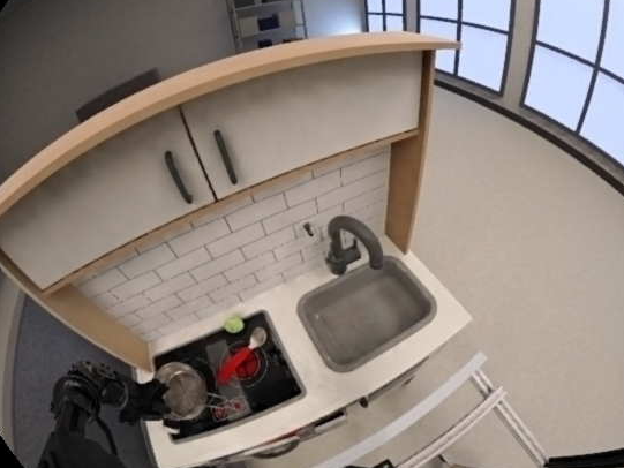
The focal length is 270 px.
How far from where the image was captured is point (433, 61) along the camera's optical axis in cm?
26.9

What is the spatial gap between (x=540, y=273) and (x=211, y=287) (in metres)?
1.61

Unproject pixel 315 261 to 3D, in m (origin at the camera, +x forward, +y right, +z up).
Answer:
(0.556, 0.007, -0.056)

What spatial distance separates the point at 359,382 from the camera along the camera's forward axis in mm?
399

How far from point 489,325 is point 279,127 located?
126.8 cm

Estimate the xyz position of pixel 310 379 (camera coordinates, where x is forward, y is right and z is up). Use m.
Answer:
(0.414, -0.005, -0.249)

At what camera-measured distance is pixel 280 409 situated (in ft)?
1.25

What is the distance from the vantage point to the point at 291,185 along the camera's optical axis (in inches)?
15.88

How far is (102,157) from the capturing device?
19.6 cm

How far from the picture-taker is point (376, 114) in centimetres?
30.8

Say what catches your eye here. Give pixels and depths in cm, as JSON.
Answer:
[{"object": "spoon", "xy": [231, 365], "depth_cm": 42.7}, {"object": "silver metal saucepan", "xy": [193, 387], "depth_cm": 36.2}]

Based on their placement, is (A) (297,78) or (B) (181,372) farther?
(B) (181,372)

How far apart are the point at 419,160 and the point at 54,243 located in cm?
51.8

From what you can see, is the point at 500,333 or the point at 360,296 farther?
the point at 500,333

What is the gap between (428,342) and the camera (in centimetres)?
42.3

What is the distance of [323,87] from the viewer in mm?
256

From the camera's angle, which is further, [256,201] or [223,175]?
[256,201]

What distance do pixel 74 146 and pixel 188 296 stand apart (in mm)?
365
